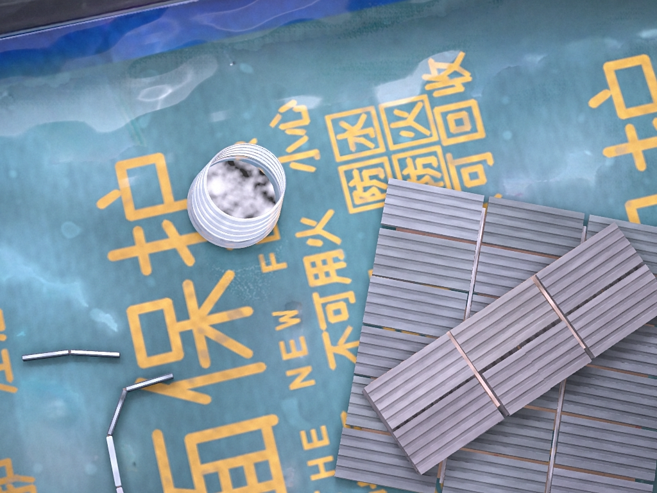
How far from the camera would you say the jointed strip at [58, 352] is, in meters?
1.56

Can you tell how far the translucent ribbed container at [225, 203] is from the camera, in meters?
1.60

distance camera pixel [550, 300]
Report lengths in meters.
1.58

For this image, determine the depth of pixel [542, 488]. Report lengths in meters.
1.55

how far away is the translucent ribbed container at [225, 203] from the jointed strip at [58, 352]
Report lengths in meters.
0.21

